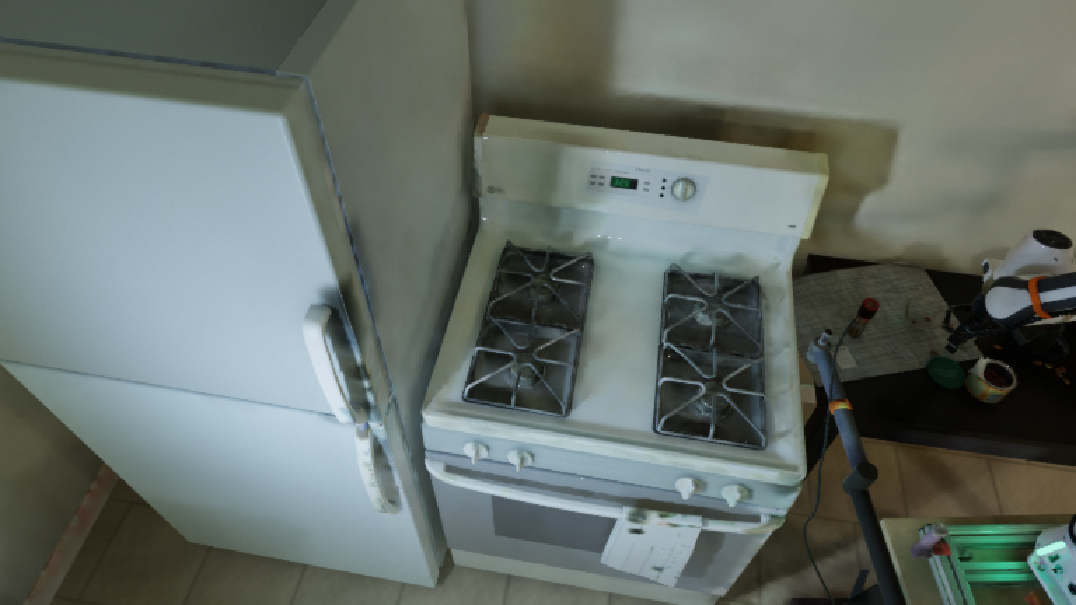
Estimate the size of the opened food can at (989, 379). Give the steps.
Physical size ≈ 10.4 cm
Opposite edges: (973, 396), (1005, 364)
Size in the image = √((1005 − 973)² + (396 − 364)²) = 45 px
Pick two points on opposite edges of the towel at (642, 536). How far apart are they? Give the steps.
Physical size ≈ 17.4 cm
Opposite edges: (613, 527), (691, 553)
Size in the image = √((691 − 613)² + (553 − 527)²) = 82 px
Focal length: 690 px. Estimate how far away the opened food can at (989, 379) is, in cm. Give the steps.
Distance = focal length × physical size ÷ size in the image = 690 × 10.4 ÷ 45 = 159.5 cm
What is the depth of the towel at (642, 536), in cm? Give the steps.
Distance = focal length × physical size ÷ size in the image = 690 × 17.4 ÷ 82 = 146.4 cm
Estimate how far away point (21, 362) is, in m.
1.297
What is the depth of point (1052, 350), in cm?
172.7
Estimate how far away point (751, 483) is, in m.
1.350
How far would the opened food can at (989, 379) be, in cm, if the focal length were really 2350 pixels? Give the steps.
Distance = focal length × physical size ÷ size in the image = 2350 × 10.4 ÷ 45 = 543.1 cm
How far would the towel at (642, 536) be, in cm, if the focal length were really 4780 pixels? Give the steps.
Distance = focal length × physical size ÷ size in the image = 4780 × 17.4 ÷ 82 = 1014.3 cm
